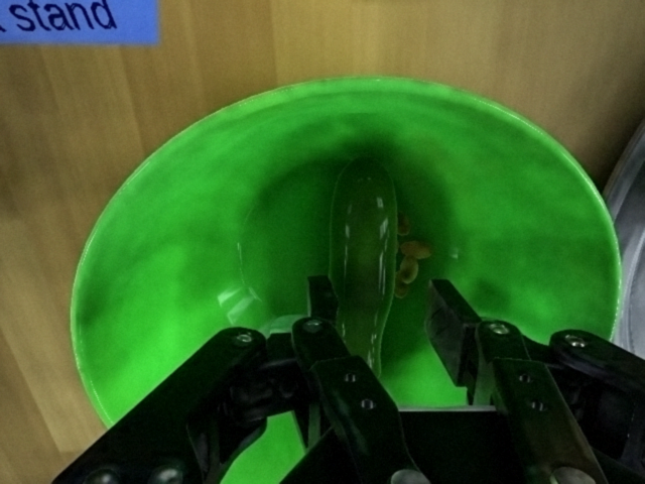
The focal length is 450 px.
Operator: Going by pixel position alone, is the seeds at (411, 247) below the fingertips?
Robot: no
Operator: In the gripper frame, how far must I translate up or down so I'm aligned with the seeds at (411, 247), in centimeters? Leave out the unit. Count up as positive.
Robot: 1.2
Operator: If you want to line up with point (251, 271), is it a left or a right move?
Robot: left
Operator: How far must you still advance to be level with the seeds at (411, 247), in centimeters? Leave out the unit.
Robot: 2.3
